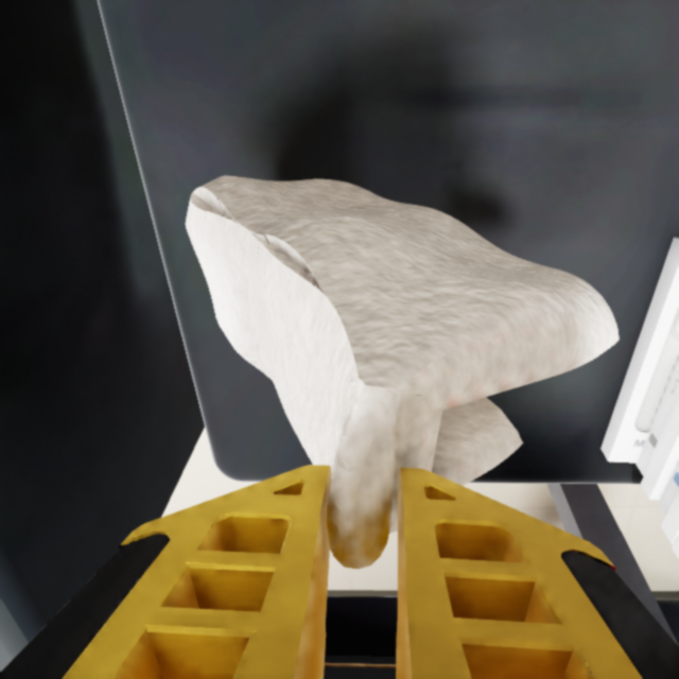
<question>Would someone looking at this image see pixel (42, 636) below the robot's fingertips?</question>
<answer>yes</answer>
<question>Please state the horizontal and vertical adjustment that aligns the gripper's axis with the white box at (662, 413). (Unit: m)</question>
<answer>right by 0.21, down by 0.15</answer>
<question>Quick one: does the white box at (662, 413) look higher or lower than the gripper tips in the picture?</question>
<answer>higher</answer>
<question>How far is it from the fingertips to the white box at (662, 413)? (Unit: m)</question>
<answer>0.34</answer>
